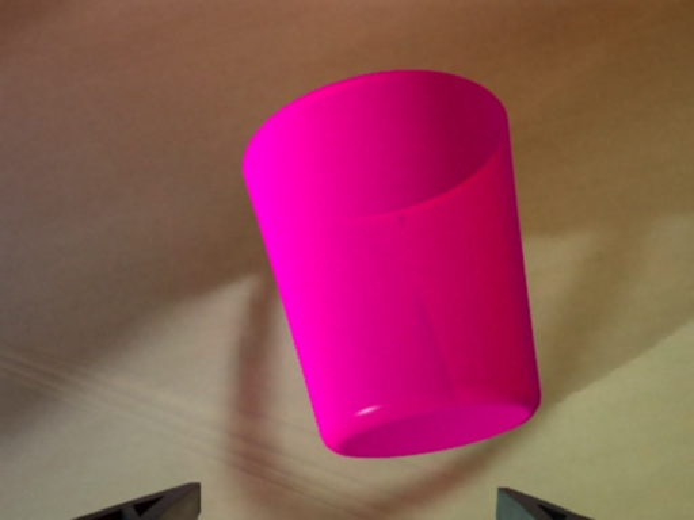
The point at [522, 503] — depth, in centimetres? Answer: 10.6 cm
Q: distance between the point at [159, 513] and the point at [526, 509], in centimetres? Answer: 4.5 cm
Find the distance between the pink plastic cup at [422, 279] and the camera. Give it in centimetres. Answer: 18.4 cm
